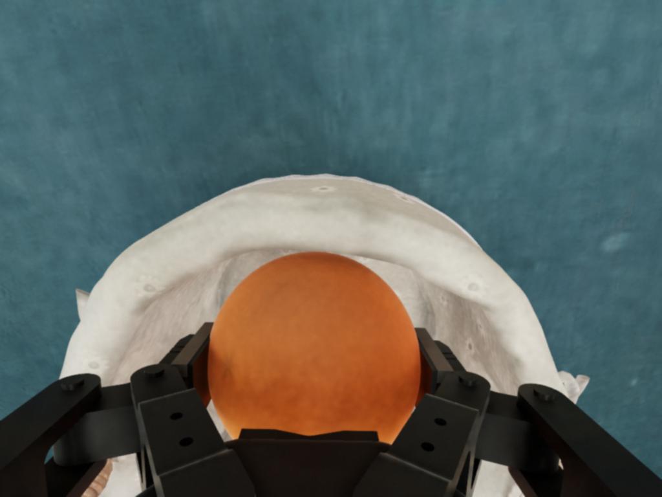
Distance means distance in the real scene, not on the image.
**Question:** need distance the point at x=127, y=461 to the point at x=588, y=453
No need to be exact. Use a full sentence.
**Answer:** distance from the point at x=127, y=461 to the point at x=588, y=453 is roughly 0.16 m

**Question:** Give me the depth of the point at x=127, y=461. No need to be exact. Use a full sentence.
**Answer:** Measured from the camera, the point at x=127, y=461 is 0.16 m away.

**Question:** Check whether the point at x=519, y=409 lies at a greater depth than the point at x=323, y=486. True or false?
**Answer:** true

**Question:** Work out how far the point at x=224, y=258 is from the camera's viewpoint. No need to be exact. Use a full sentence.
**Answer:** The z-distance from the camera to the point at x=224, y=258 is 0.12 m.

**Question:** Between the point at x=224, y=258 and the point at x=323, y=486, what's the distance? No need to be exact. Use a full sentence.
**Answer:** The real-world distance between the point at x=224, y=258 and the point at x=323, y=486 is approximately 0.07 m.

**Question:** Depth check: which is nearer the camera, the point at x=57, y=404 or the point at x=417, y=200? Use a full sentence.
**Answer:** Out of the point at x=57, y=404 and the point at x=417, y=200, closest to the camera is the point at x=57, y=404.

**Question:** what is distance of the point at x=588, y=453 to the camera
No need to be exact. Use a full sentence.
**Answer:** The image puts the point at x=588, y=453 at a depth of 0.08 m.

